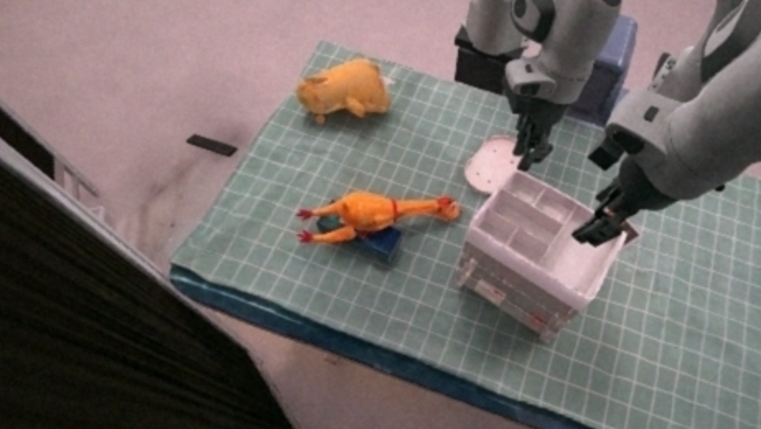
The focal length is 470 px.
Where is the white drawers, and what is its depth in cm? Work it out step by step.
Pixel: (547, 281)
Edges: (474, 214), (596, 294)
Span in the image = √((596 - 474)² + (294 - 214)²) = 146 px
True span ≈ 21.4 cm
Distance = focal length · true span / span in the image = 470 · 21.4 / 146 = 68.9 cm
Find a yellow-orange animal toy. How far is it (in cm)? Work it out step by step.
Pixel: (354, 76)
Edges: (300, 83), (385, 89)
Span in the image = √((385 - 300)² + (89 - 83)²) = 85 px
True span ≈ 18.2 cm
Distance = focal length · true span / span in the image = 470 · 18.2 / 85 = 100.6 cm
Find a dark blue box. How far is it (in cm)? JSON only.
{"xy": [376, 241], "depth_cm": 92.2}
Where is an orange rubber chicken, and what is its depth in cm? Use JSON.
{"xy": [358, 207], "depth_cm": 88.1}
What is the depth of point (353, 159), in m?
1.04
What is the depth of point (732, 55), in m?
0.41
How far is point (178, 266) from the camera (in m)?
0.92
